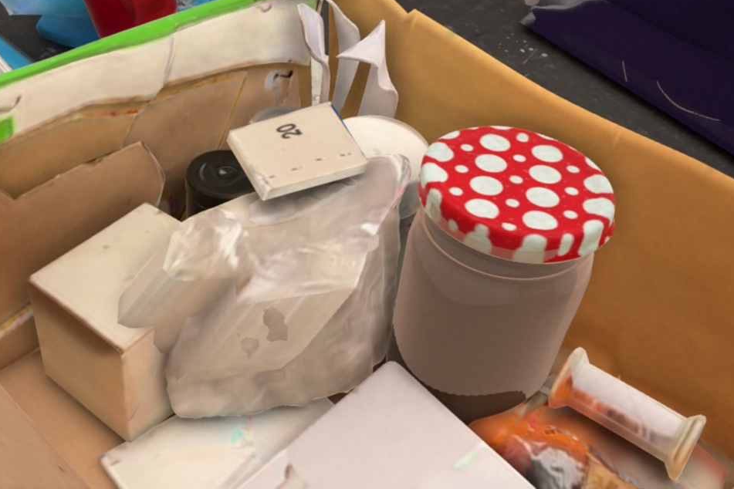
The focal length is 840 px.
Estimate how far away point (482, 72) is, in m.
0.305
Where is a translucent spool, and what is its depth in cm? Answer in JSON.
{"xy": [678, 433], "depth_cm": 26.6}
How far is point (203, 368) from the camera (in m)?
0.263
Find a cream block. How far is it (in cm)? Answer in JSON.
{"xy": [79, 356], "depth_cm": 27.3}
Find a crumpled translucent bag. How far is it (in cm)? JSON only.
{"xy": [248, 331], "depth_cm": 26.0}
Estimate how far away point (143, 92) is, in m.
0.295
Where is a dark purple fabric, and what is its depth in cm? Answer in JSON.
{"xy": [676, 20], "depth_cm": 45.3}
